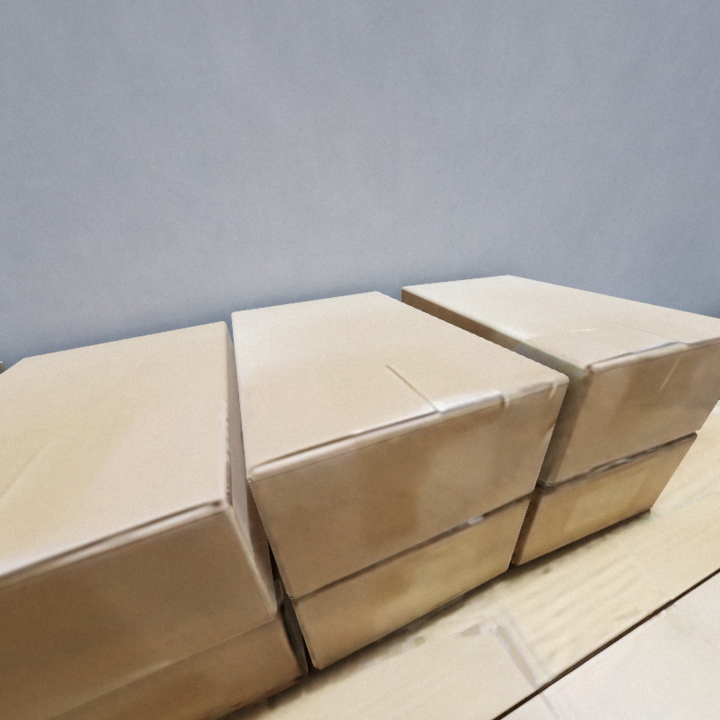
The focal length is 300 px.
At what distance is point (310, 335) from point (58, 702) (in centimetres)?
13.3

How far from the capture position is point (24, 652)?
0.058 m

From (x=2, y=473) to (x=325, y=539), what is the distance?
0.088m

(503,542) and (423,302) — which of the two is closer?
(503,542)

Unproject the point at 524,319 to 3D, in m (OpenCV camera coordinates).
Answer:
(0.079, -0.016, 0.146)

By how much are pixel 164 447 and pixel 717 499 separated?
0.962 feet

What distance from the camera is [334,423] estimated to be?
0.263ft

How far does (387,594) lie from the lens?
106 millimetres

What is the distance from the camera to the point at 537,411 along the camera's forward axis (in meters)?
0.096

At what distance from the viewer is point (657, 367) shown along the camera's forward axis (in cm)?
10.9

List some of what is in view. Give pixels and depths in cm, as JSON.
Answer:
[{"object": "carton", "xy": [568, 523], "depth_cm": 14.0}]

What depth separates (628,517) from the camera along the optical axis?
0.162 metres

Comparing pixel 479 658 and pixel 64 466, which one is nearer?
pixel 64 466

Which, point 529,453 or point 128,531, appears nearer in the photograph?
point 128,531

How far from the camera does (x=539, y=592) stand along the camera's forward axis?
0.132 m

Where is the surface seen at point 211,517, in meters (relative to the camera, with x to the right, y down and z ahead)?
(-0.033, 0.036, 0.063)

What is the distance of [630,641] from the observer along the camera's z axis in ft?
0.371
